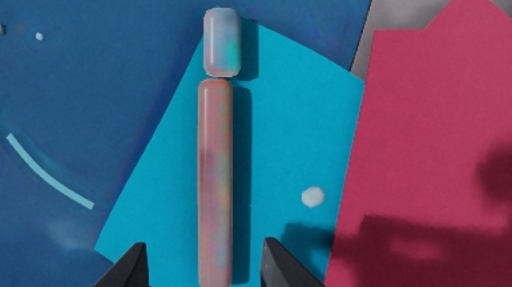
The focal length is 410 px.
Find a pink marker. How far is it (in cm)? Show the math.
Position in the image: (221, 129)
Endpoints: (198, 184), (232, 184)
Size in the image = 232 - 198 = 34 px
Physical size ≈ 1.4 cm
Distance from the camera = focal length · physical size / size in the image = 410 · 1.4 / 34 = 16.9 cm
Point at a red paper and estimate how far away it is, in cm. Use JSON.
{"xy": [487, 245], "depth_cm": 18.2}
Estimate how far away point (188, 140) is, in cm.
17.9
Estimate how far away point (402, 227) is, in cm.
17.9
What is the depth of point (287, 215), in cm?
18.1
